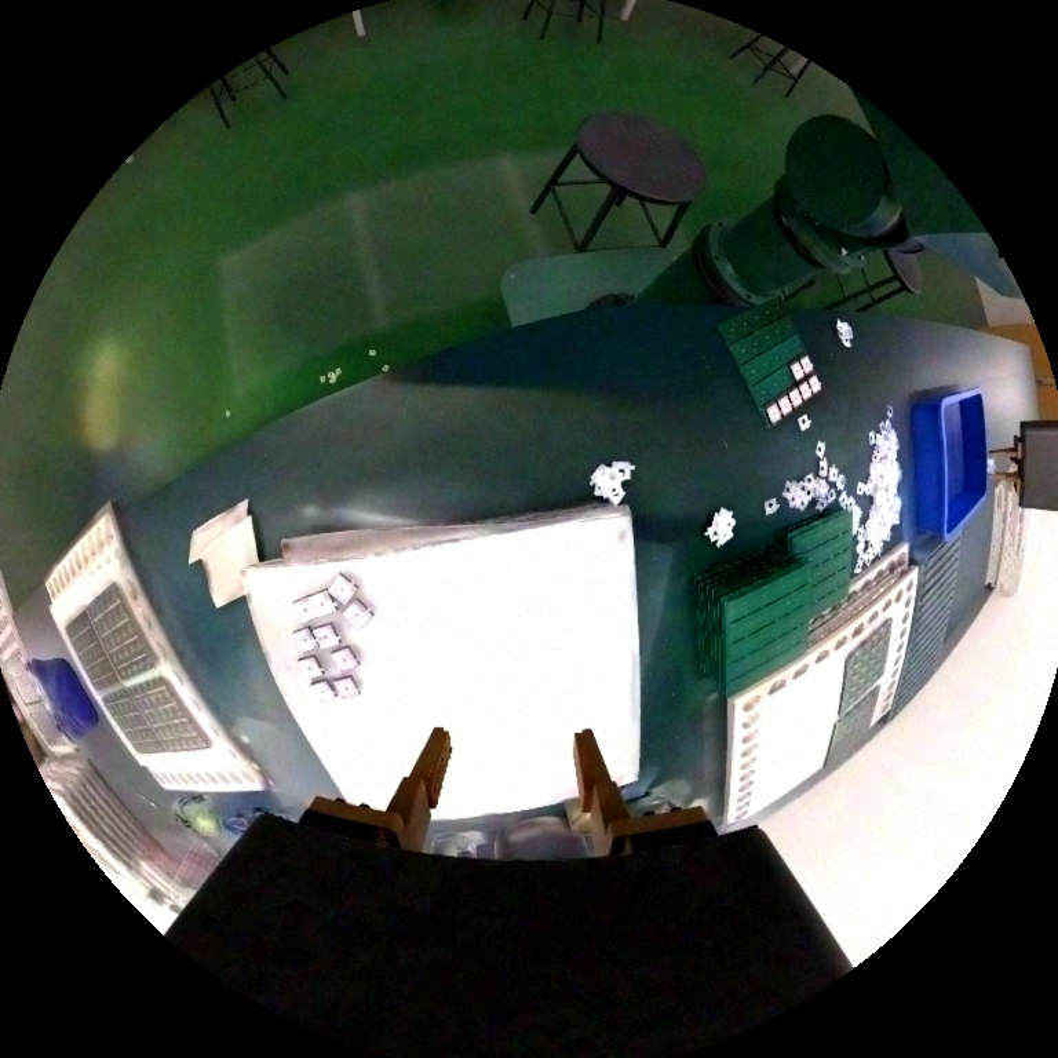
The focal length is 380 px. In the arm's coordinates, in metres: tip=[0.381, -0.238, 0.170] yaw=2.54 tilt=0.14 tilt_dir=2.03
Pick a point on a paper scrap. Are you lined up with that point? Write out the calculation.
Paper scrap: at (234, 555)
Going straight down, the gripper lands at: (497, 616)
Offset right in the picture: about -0.243 m
Offset up in the picture: about 0.037 m
Picture right, in the arm's axes = (cos(yaw), sin(yaw)) = (cos(2.54), sin(2.54)) = (-0.824, 0.566)
Picture up, in the arm's axes = (-sin(yaw), cos(yaw)) = (-0.566, -0.824)
Move = offset right * picture right + offset up * picture up = -0.243 * (-0.824, 0.566) + 0.037 * (-0.566, -0.824) = (0.179, -0.168) m
Target = tip + move = (0.381, -0.238) + (0.179, -0.168) = (0.560, -0.406) m
Length of the move = sqrt(0.179^2 + (-0.168)^2) = 0.245 m
Lined up (within 0.02 m)? 0.245 >= 0.02, so no
